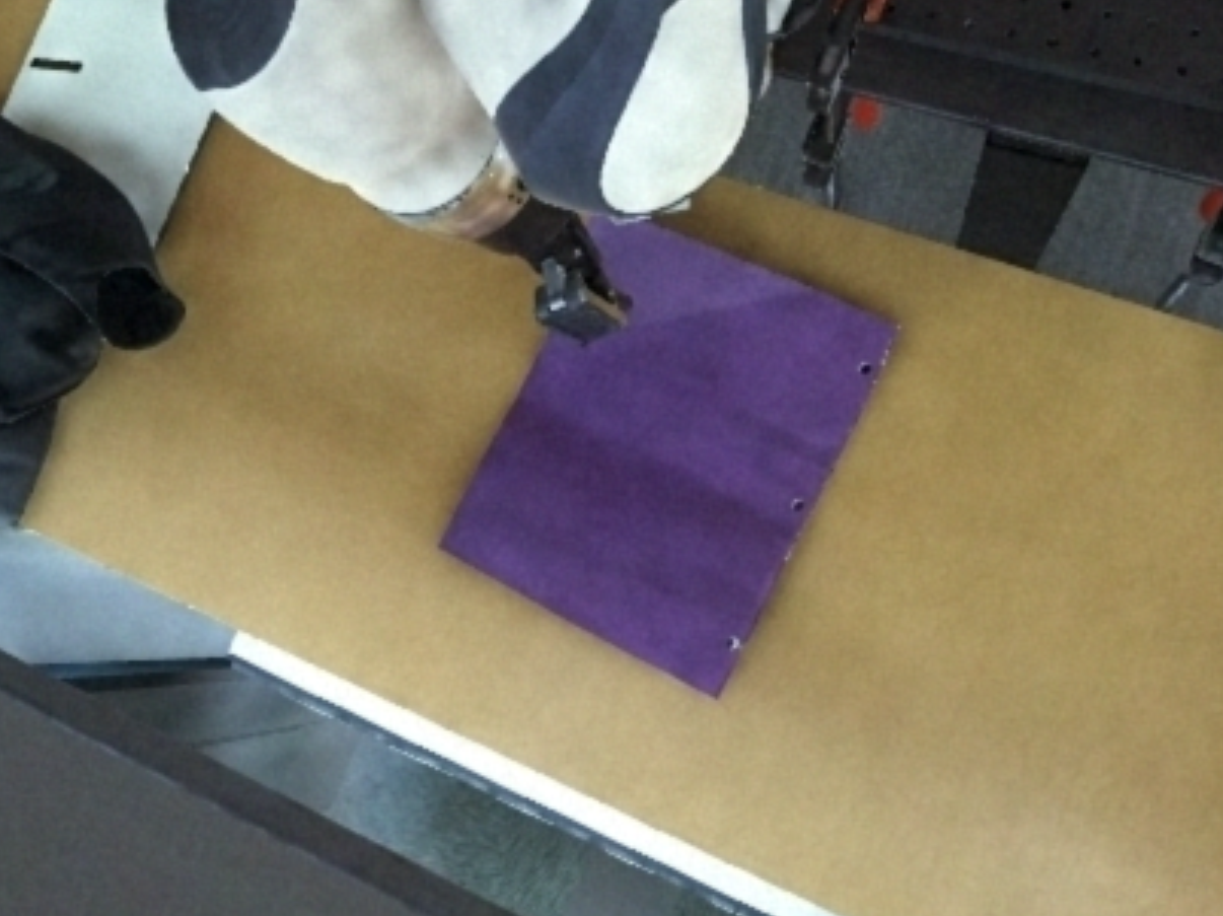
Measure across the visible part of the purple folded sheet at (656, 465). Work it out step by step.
Physical size ≈ 29.0 cm
Edge pixels: (581, 626), (751, 262)
Size in the image = √((751 - 581)² + (626 - 262)²) = 402 px
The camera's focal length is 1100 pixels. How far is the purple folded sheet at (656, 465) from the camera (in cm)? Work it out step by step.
Distance = focal length × physical size / size in the image = 1100 × 29.0 / 402 = 79.4 cm
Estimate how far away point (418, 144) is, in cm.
44.2
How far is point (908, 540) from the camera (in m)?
0.759
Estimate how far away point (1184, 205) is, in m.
1.454
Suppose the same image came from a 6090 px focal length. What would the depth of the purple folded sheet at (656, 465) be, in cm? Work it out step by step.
Distance = focal length × physical size / size in the image = 6090 × 29.0 / 402 = 439.3 cm
